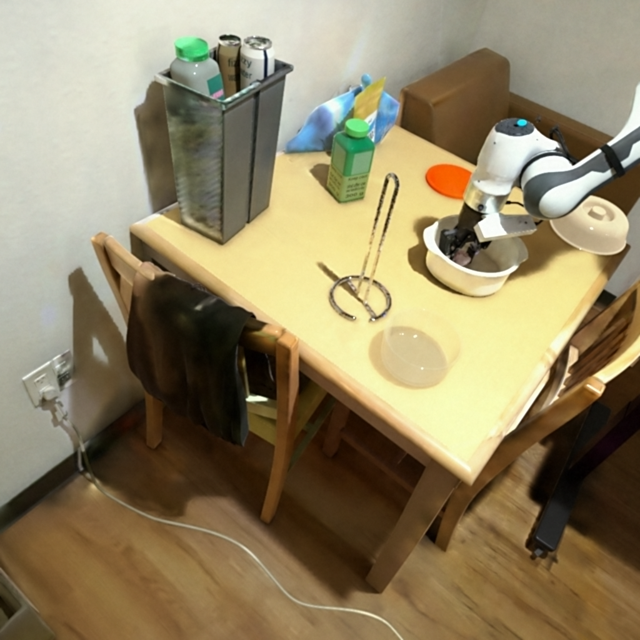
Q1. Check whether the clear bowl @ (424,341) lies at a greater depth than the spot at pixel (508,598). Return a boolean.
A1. False

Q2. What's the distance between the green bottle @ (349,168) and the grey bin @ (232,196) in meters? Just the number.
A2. 0.32

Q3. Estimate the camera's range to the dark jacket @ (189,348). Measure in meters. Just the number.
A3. 1.00

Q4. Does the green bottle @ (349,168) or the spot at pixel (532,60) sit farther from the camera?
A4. spot at pixel (532,60)

